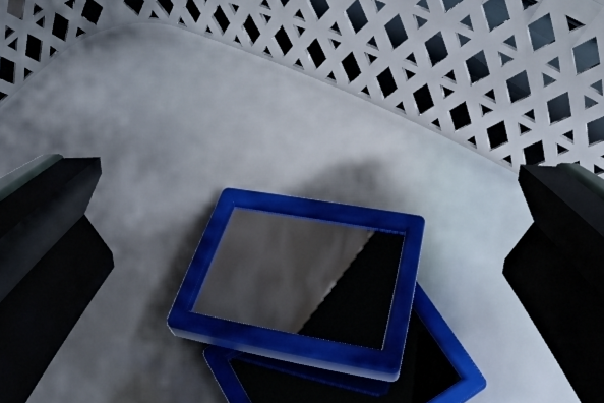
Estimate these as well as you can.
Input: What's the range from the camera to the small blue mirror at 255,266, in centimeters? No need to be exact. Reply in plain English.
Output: Along the camera's viewing axis, the small blue mirror at 255,266 is 13 centimeters out.
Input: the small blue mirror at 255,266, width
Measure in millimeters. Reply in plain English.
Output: In reality, the small blue mirror at 255,266 is 52 millimeters wide.
